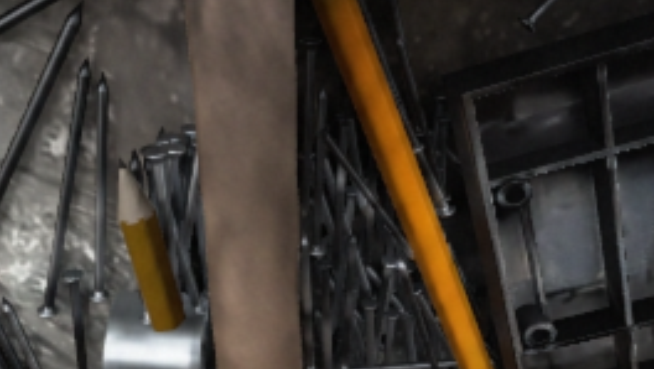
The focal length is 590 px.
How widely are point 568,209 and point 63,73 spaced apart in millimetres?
104

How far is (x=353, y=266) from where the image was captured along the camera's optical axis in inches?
5.10

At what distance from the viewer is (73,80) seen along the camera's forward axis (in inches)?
4.42

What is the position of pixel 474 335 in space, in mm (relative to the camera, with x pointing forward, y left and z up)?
(135, -31, -33)

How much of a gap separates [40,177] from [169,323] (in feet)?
0.140

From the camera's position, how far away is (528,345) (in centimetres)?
13.1

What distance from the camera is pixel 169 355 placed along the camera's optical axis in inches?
4.61

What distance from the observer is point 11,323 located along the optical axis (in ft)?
0.434

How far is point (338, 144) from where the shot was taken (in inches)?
4.75

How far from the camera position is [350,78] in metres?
0.108

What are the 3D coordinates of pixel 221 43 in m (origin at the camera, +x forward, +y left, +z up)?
(0.045, 0.009, 0.011)

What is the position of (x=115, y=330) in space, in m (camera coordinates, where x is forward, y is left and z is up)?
(0.117, 0.043, -0.029)

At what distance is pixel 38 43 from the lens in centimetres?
10.8

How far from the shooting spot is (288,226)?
5.3 cm

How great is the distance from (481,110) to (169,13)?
0.062 m
